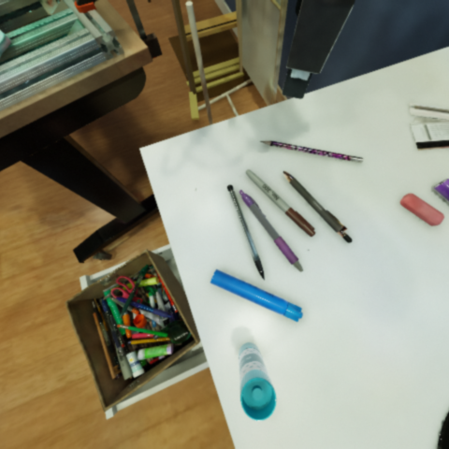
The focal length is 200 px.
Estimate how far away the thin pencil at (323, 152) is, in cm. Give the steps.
True size: about 16.2 cm
Edges: (261, 141), (362, 160)
Size in the image = sqrt((362 - 261)^2 + (160 - 141)^2) = 103 px
Depth = focal length * true size / size in the image = 200 * 16.2 / 103 = 31.5 cm
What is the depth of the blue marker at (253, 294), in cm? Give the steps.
True size: about 11.7 cm
Edges: (213, 276), (302, 316)
Size in the image = sqrt((302 - 213)^2 + (316 - 276)^2) = 98 px
Depth = focal length * true size / size in the image = 200 * 11.7 / 98 = 23.9 cm
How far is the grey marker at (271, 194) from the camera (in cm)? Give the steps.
True size: about 13.6 cm
Edges: (246, 171), (314, 234)
Size in the image = sqrt((314 - 246)^2 + (234 - 171)^2) = 93 px
Depth = focal length * true size / size in the image = 200 * 13.6 / 93 = 29.2 cm
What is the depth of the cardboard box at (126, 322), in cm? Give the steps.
True size: about 24.4 cm
Edges: (98, 279), (159, 374)
Size in the image = sqrt((159 - 98)^2 + (374 - 279)^2) = 113 px
Depth = focal length * true size / size in the image = 200 * 24.4 / 113 = 43.2 cm
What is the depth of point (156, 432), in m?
0.813
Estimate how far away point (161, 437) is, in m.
0.809
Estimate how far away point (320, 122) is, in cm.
35.0
